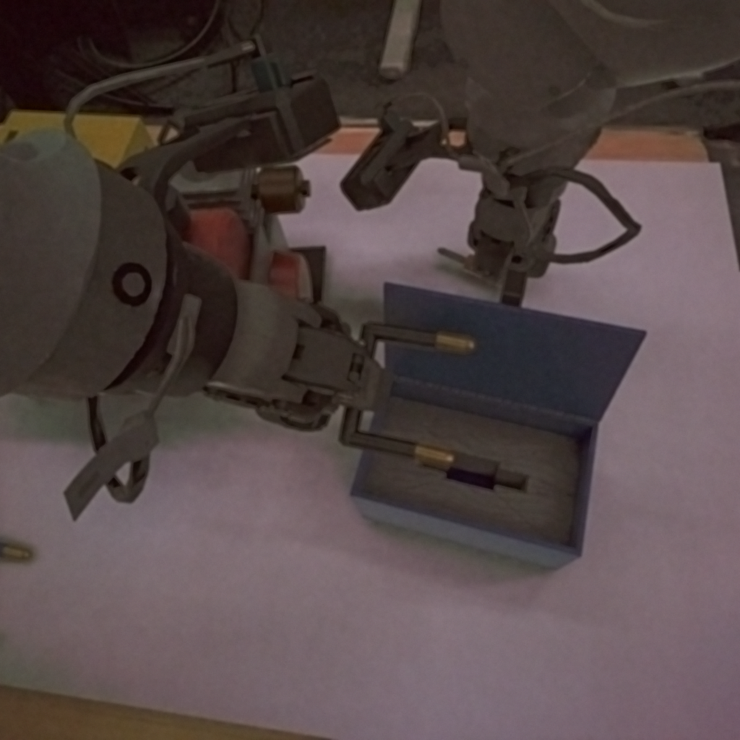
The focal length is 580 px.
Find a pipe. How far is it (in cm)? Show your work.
Position in the image: (410, 447)
Endpoints: (341, 422), (439, 463)
Apparent size = sqrt((439 - 341)^2 + (463 - 422)^2) = 106 px
Actual size: about 5.7 cm
Depth = focal length * actual size / apparent size = 580 * 5.7 / 106 = 31.2 cm
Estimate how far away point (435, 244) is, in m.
0.524
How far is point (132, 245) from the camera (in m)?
0.162
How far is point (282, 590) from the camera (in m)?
0.408
